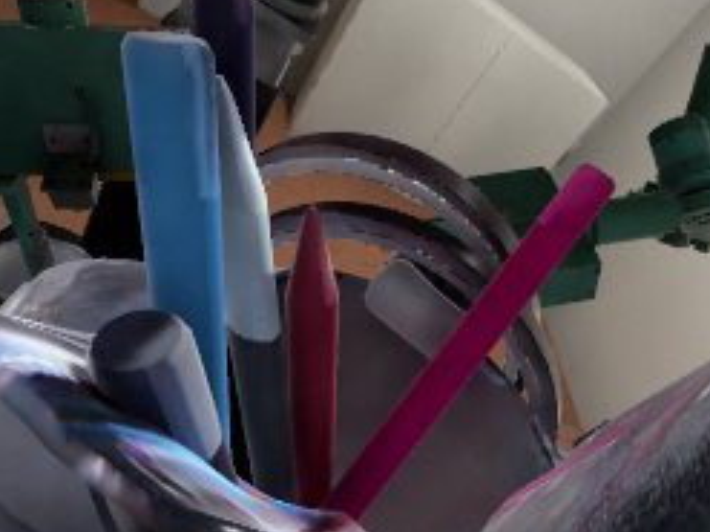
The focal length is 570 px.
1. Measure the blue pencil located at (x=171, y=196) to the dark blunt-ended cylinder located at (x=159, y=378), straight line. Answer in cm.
They're about 1.8 cm apart.
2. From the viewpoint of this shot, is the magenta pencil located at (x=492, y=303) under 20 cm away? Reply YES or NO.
YES
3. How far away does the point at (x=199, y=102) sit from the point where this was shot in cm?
The depth is 5.0 cm.
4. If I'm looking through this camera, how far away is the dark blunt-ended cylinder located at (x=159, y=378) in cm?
That's 4.1 cm.
